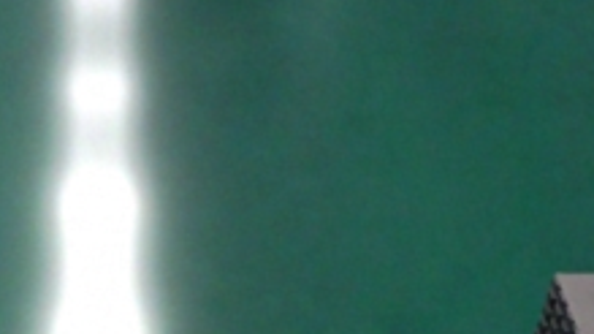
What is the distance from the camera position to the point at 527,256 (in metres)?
0.231

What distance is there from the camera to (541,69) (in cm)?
25.9

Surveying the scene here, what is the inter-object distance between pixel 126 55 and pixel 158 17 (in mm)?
14

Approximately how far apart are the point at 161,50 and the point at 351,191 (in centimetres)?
5.5

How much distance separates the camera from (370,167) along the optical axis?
239 millimetres

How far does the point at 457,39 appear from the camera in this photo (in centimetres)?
26.1

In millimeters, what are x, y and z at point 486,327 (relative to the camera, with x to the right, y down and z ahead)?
(36, 31, 222)

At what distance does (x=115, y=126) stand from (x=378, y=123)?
58 millimetres

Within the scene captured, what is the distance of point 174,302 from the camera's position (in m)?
0.217

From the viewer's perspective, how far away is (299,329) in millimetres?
217

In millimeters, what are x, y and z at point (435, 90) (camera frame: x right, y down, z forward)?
(31, -17, 252)

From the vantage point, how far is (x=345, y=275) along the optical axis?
22.4 centimetres

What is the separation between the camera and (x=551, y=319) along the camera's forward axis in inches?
4.18

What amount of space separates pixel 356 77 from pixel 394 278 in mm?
51

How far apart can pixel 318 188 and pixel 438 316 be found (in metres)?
0.036

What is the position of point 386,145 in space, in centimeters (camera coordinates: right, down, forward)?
(1.9, -0.5, 24.3)

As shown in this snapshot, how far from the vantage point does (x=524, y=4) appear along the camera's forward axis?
26.9cm

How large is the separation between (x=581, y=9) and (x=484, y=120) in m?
0.043
